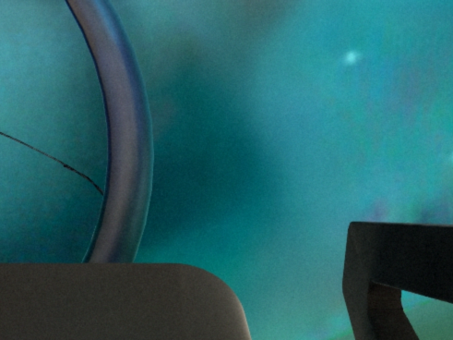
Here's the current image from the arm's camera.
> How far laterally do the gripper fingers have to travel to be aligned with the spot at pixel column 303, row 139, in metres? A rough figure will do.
Right by 0.05 m.
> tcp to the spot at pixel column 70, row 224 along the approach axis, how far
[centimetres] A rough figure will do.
11 cm.
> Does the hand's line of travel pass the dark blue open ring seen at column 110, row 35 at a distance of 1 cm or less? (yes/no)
No.
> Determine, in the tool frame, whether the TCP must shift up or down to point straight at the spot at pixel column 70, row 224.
Down.
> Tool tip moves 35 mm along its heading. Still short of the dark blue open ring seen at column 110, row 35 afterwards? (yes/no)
Yes.
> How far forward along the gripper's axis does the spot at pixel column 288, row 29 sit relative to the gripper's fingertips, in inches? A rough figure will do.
4 in.
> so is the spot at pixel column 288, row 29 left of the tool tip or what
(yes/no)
No.
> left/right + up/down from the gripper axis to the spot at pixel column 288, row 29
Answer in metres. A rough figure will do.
Right by 0.05 m, up by 0.03 m.
